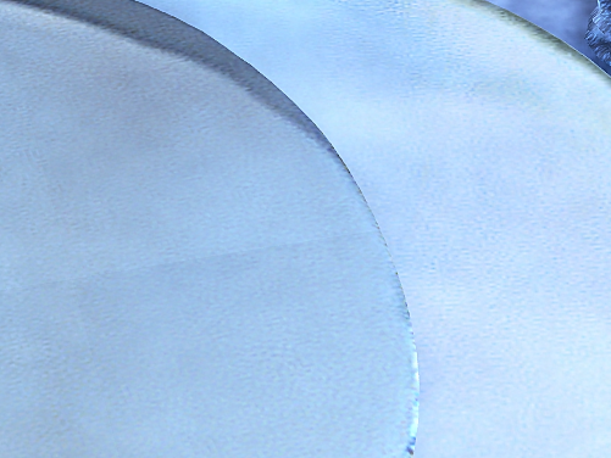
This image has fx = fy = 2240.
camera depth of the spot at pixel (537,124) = 70.5 cm
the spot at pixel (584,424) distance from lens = 60.5 cm
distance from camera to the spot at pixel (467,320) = 63.8 cm
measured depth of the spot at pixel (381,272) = 65.1 cm
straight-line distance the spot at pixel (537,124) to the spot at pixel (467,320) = 9.3 cm
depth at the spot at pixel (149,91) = 71.6 cm
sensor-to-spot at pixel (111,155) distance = 69.1 cm
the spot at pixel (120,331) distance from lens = 63.1 cm
